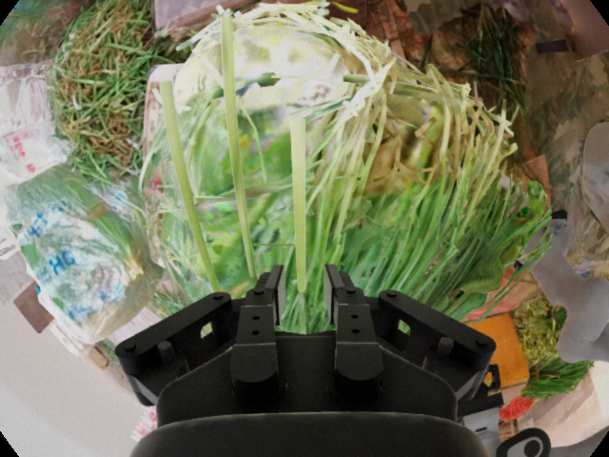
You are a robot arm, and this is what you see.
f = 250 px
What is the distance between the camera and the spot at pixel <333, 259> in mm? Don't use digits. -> One hundred eighty millimetres
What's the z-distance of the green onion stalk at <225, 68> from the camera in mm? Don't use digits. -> Ninety millimetres
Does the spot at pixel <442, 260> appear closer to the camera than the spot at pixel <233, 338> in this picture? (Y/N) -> N
